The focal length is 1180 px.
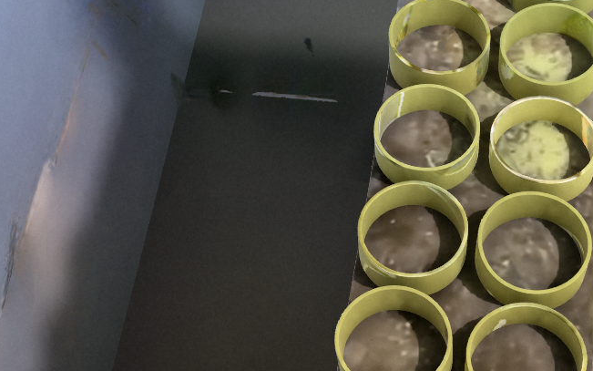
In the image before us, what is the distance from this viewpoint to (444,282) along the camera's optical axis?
0.54 meters

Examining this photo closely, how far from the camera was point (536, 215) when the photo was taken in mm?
561

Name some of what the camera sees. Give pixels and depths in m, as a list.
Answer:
- yellow ring (560,112): 0.581 m

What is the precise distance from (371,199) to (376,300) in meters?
0.05

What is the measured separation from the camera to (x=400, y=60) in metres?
0.59

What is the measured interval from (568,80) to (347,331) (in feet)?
0.54

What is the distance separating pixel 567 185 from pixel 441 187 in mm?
60

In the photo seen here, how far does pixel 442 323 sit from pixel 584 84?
0.484 feet

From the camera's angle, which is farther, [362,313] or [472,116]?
[472,116]

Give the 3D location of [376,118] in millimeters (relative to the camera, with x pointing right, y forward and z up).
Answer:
(39, 578, 33)

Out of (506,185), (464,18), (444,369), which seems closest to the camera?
(444,369)

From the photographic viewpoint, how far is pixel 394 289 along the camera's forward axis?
52.7 cm

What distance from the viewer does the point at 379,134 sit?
587 mm

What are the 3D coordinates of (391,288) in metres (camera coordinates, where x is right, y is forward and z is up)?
(0.042, 0.527, -0.046)

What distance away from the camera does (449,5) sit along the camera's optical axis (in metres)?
0.61

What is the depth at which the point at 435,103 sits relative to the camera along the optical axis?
0.59m

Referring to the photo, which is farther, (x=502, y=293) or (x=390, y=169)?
(x=390, y=169)

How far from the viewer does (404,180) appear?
0.57 meters
